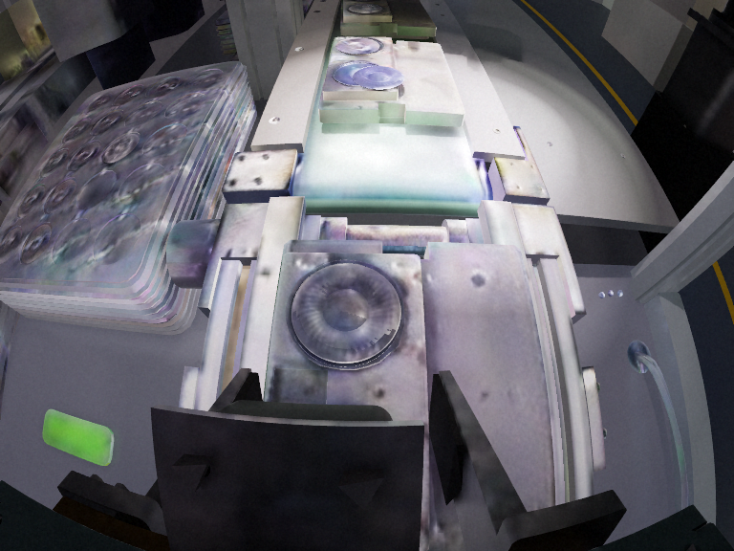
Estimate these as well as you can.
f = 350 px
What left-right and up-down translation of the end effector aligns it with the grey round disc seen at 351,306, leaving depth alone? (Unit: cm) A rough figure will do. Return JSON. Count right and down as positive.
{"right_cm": 0, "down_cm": -3}
